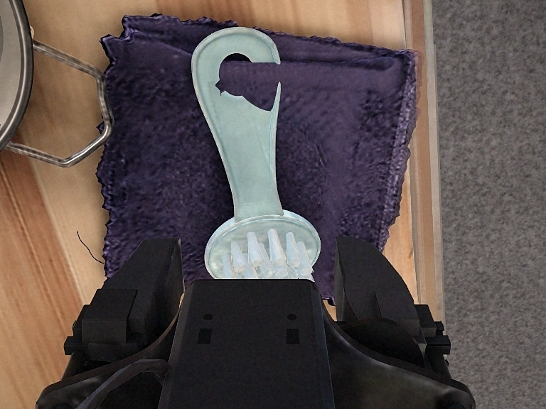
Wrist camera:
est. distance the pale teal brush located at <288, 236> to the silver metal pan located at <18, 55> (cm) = 10.7
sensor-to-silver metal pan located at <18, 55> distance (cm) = 18.9
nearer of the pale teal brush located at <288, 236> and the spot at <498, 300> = pale teal brush located at <288, 236>
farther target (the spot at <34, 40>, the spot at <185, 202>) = spot at <185, 202>
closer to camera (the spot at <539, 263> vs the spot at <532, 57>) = spot at <532, 57>
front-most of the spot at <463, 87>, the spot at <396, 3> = spot at <396, 3>
